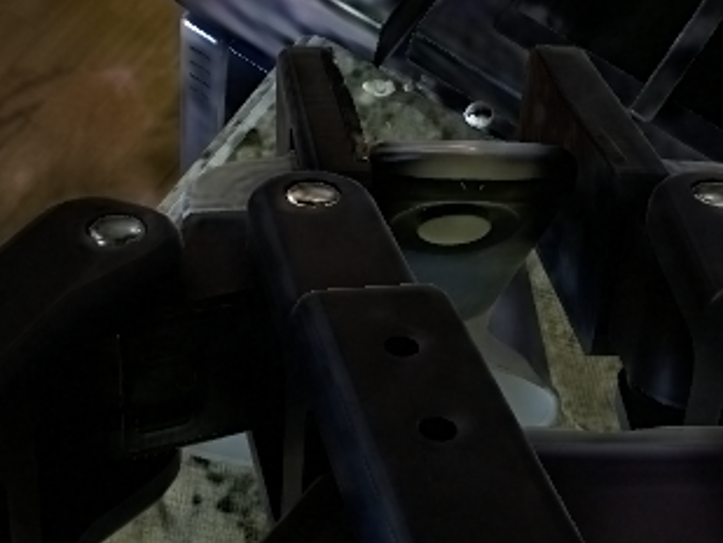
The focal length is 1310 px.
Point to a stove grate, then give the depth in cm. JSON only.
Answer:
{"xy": [480, 55], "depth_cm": 38.4}

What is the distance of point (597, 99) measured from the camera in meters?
0.149

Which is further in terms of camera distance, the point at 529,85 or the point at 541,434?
the point at 529,85

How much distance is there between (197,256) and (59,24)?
54.04 inches

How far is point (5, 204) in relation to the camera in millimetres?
1340

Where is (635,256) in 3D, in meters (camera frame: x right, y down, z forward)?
(0.027, -0.002, 0.134)

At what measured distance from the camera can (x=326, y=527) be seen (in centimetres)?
8.8

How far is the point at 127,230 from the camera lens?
11.3cm

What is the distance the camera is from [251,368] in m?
0.121

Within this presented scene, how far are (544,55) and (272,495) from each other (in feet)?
0.222

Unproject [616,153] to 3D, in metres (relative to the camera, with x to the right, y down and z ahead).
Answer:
(0.026, -0.012, 0.137)

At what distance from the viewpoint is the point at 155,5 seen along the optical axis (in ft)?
4.763

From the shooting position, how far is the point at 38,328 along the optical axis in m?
0.100

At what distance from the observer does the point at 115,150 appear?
1379mm

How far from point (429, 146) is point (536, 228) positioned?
20 mm

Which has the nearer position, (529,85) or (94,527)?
(94,527)

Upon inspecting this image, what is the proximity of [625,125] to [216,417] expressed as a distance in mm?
55
